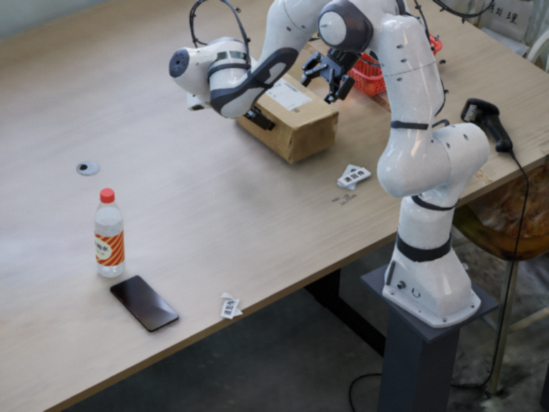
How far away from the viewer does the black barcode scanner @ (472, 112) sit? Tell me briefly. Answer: About 3.59 m from the camera.
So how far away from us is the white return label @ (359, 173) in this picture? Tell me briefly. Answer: The depth is 3.44 m.
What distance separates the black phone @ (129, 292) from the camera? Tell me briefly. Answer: About 3.09 m.
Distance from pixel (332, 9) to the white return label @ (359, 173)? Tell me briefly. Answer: I'd say 0.66 m.
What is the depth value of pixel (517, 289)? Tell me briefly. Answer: 4.26 m, roughly.
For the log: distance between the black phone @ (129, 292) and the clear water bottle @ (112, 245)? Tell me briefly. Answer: approx 0.11 m
